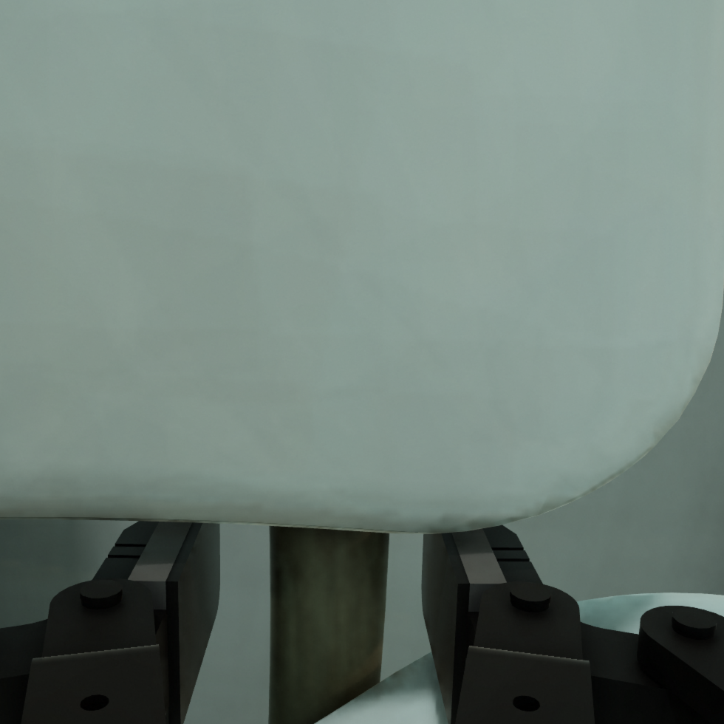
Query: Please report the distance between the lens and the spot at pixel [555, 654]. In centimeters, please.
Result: Approximately 10.0 cm.
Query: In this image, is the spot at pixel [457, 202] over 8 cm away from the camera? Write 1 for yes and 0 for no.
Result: 1
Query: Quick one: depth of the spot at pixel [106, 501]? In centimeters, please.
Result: Roughly 11.4 cm.
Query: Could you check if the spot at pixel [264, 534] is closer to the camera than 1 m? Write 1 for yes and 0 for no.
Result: 1
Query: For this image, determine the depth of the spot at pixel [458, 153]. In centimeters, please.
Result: About 11.3 cm from the camera.
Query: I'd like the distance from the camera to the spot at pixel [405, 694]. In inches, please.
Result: About 6.0 in from the camera.
